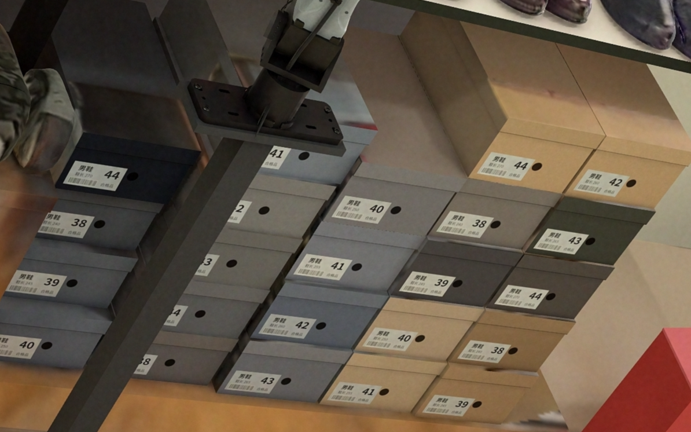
Query: How far into the scene is the brown shoe box at (530,160), counting from the camera? Reply in plain English.
Result: Along the camera's viewing axis, the brown shoe box at (530,160) is 11.4 feet out.
Query: How much is the distance from the dark navy shoe box at (144,187) to the brown shoe box at (530,160)? Reply in plain English.
Result: A string stretched from the dark navy shoe box at (144,187) to the brown shoe box at (530,160) would measure 2.0 feet.
Query: Tell me the distance from the viewpoint to the blue grey shoe box at (291,382). Reply in plain English.
Result: From the lens, the blue grey shoe box at (291,382) is about 12.1 feet away.
Query: Check whether the distance from the camera to pixel (13,277) is below 20 feet.
Result: Yes
Query: Are the camera and pixel (304,375) separated by more than 20 feet?
Result: No
Query: What distance separates the dark navy shoe box at (144,187) from the camera? Reply in plain English.
Result: The estimated depth of the dark navy shoe box at (144,187) from the camera is 10.9 feet.
Query: What's the depth of pixel (617,429) in this frame? Reply in plain English.
Result: Measured from the camera, pixel (617,429) is 13.0 feet away.
